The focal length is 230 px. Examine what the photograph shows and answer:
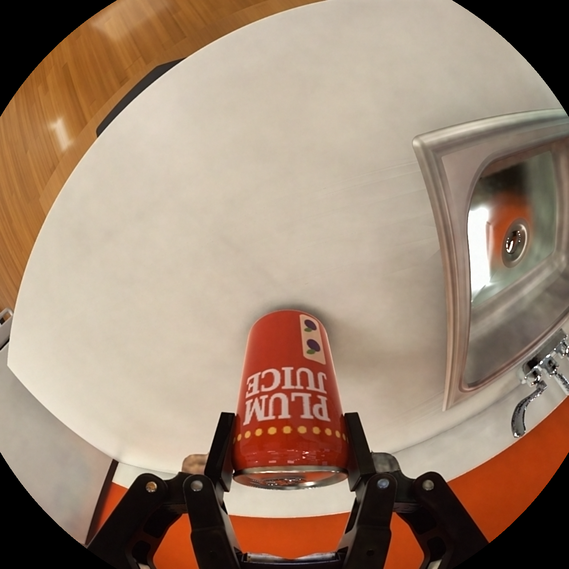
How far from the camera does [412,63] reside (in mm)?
76

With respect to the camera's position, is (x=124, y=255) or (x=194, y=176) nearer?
(x=194, y=176)

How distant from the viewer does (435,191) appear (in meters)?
0.115

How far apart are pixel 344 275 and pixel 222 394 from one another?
176 millimetres

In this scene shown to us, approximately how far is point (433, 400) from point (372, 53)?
0.366m

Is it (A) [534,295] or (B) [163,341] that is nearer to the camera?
(B) [163,341]

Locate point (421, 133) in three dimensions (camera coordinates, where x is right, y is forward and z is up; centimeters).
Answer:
(8.4, 10.0, 9.3)

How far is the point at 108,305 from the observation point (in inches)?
6.46

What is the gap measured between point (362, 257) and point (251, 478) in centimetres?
14.3

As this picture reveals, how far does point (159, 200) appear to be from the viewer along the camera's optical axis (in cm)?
12.4

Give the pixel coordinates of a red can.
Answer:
(298, 366)

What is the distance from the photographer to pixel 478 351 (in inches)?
10.56

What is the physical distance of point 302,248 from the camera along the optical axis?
0.140 metres

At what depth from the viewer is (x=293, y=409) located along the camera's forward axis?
8.5 centimetres

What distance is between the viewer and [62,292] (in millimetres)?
160

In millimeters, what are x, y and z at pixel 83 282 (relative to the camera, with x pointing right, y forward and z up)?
(-186, 153, 2)

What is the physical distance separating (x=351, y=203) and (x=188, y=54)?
1.181 metres

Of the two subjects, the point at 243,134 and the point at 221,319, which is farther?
the point at 221,319
